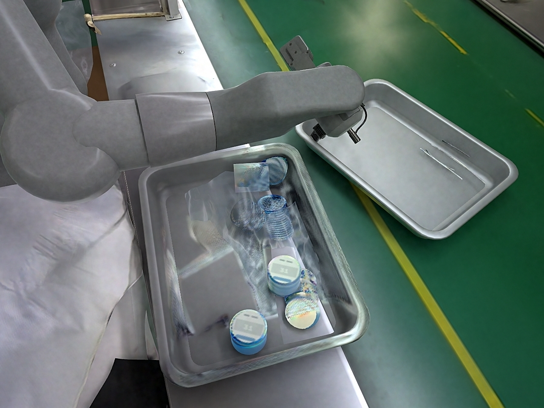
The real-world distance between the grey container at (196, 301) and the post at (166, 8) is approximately 0.818m.
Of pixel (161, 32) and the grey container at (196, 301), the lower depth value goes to the grey container at (196, 301).
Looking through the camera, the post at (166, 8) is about 1.091m away.
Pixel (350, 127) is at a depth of 0.567m.
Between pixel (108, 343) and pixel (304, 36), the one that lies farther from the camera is pixel (304, 36).
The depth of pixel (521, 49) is 1.089m.
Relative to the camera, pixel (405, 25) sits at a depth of 1.145m.
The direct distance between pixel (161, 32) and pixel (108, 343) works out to 0.752m.
